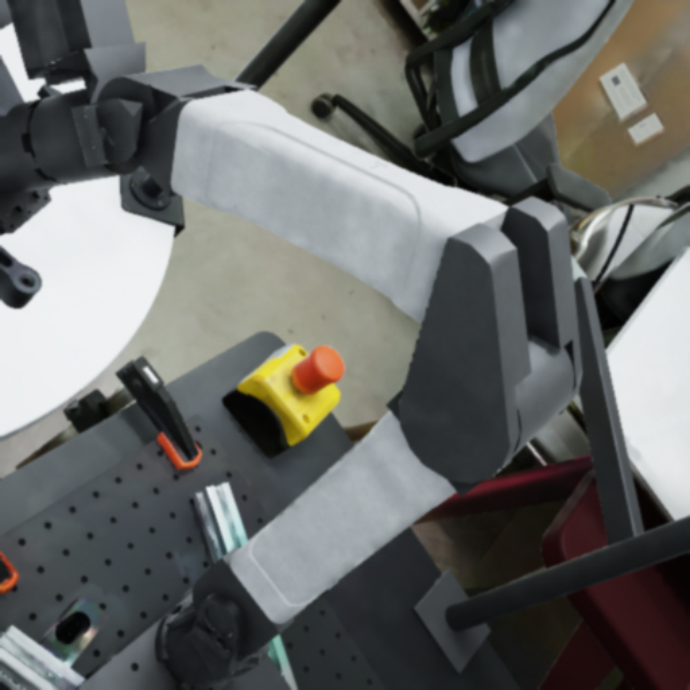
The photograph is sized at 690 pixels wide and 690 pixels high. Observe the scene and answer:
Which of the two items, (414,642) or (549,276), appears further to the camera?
(414,642)

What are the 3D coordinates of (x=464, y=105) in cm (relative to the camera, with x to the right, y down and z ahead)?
(28.8, -57.8, 234.2)

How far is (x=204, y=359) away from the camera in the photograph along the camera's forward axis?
2066mm

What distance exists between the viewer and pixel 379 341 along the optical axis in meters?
2.453

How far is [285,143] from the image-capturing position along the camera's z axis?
1.684 feet

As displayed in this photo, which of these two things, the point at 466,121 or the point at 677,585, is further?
the point at 466,121

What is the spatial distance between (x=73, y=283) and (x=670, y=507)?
3.494 feet

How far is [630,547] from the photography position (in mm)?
841

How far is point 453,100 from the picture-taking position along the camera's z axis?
2.351m

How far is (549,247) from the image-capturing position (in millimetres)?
486

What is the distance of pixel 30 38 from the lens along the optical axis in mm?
585

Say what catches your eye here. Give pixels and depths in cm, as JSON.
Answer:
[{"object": "yellow emergency stop box", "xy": [271, 426], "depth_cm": 92.0}]

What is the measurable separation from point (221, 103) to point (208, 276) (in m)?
1.660

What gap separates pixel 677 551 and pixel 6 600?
537mm

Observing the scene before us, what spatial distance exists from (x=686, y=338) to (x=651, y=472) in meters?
0.412

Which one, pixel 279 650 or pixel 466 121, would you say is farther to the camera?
pixel 466 121

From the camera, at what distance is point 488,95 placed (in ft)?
7.506

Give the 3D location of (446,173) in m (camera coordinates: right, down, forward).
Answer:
(0.269, -0.454, 2.560)
